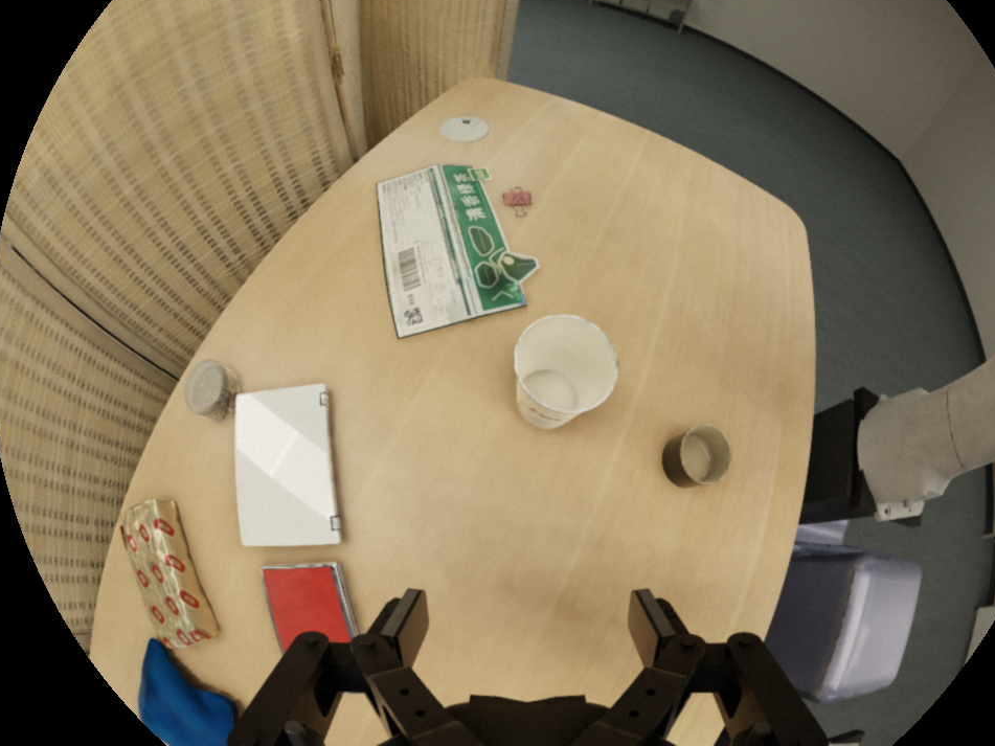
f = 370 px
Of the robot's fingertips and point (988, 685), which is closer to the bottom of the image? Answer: point (988, 685)
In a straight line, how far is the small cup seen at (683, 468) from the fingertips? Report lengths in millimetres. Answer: around 200 millimetres
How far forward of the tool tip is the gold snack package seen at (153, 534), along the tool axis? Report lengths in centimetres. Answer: around 6.5 centimetres
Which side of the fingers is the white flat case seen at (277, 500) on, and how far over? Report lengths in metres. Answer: 0.213 metres left
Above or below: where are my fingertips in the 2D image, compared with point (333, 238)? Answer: below
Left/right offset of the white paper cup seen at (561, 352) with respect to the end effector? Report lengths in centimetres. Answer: 2.7 centimetres right
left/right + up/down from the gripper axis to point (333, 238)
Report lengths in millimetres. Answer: 232 millimetres left and 262 millimetres up
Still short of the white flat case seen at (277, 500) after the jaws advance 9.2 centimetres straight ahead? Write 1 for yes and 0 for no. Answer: 1
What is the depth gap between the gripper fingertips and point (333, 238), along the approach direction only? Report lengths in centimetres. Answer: around 23.1 centimetres
